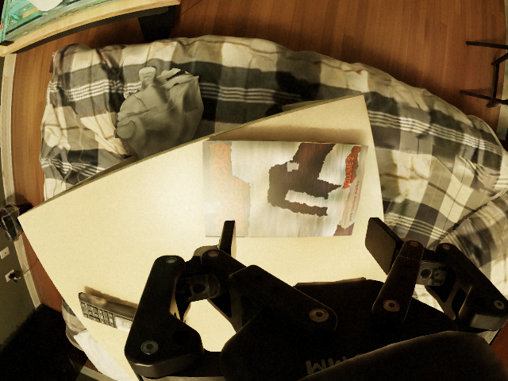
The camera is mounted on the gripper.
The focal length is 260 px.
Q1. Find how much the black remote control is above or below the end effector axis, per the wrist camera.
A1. 20.5 cm down

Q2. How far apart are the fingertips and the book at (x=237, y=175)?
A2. roughly 10.7 cm

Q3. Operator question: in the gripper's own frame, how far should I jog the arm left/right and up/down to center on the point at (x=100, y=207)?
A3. 23.5 cm left and 4.1 cm down

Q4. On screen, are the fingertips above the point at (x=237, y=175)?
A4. no

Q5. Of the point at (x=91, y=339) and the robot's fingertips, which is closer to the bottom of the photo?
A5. the point at (x=91, y=339)

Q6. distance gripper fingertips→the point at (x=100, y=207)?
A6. roughly 26.9 cm

